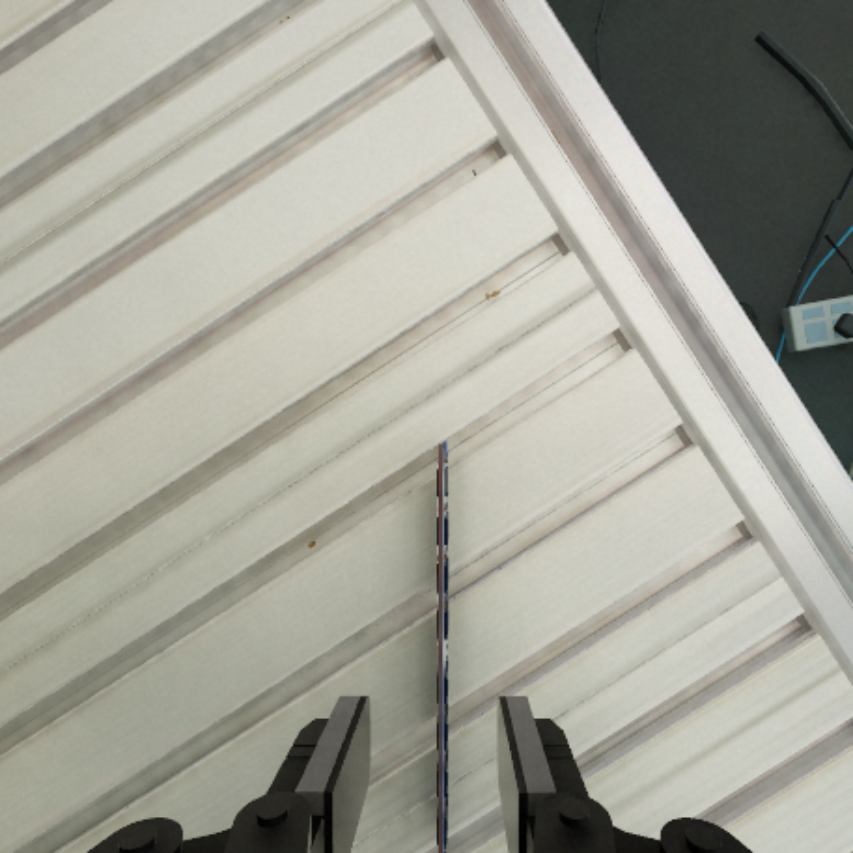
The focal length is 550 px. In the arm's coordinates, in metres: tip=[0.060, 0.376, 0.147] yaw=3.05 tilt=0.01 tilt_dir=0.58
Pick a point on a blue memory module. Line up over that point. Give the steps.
Blue memory module: at (445, 738)
Where the gripper would land: (441, 636)
Error right in the image ≈ 0.002 m
Error up in the image ≈ -0.023 m
Image right, in the arm's axes = (cos(yaw), sin(yaw)) = (cos(3.05), sin(3.05)) = (-0.996, 0.091)
Image up, in the arm's axes = (-sin(yaw), cos(yaw)) = (-0.091, -0.996)
Move = error right × image right + error up × image up = 0.002 × (-0.996, 0.091) + (-0.023) × (-0.091, -0.996) = (0.000, 0.023) m
New position = tip + move = (0.060, 0.376) + (0.000, 0.023) = (0.060, 0.399) m
Distance to move = √(0.000² + 0.023²) = 0.023 m
Lined up before the move (within 0.02 m)? 0.023 ≥ 0.02, so no
